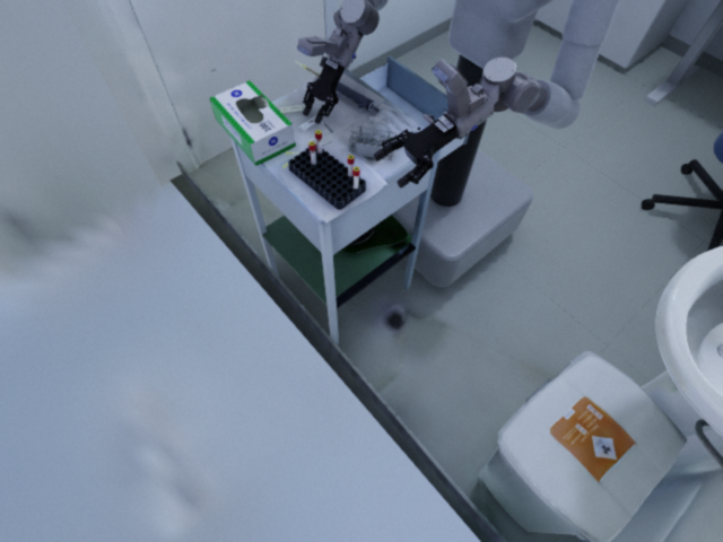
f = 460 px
**Determine whether the white bin at 590,473 is positioned at a distance of less than 70 centimetres from the camera. True or false?**
false

**How far apart, point to point, are the white sheet at 311,194 and the point at 673,163, in cm? Don't use digits.**
two hundred five centimetres

**Please report the distance between the lens and the black tube rack at 337,188. In cm, please. Don't use digits.**
one hundred six centimetres

**Find the depth of the grey wire rack at 362,146. In cm, please. Don't use digits.**
one hundred eleven centimetres

**closest to cam between the dark grey pipette at 368,103 and the point at 592,291?**
the dark grey pipette at 368,103

**Give me the depth of the white sheet at 311,194. In cm, please. Don't use digits.**
one hundred eight centimetres

**Would you say the point at 434,312 or the glove box at 255,133 is farther from the camera?**
the point at 434,312

